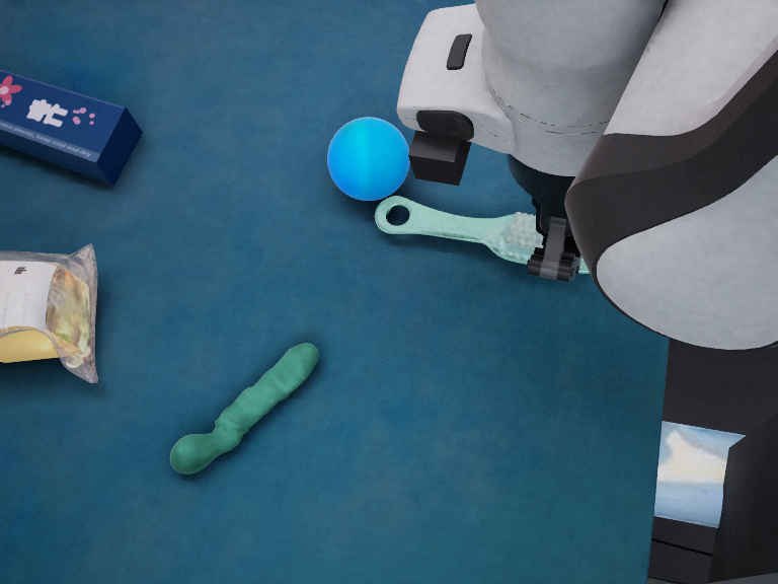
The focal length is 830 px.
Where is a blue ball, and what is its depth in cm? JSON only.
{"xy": [376, 152], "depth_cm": 59.5}
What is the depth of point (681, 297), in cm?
26.3
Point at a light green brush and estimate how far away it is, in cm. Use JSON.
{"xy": [511, 229], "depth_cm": 58.8}
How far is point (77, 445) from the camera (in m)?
0.600
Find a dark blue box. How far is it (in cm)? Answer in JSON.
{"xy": [67, 127], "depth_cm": 65.9}
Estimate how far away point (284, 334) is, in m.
0.614
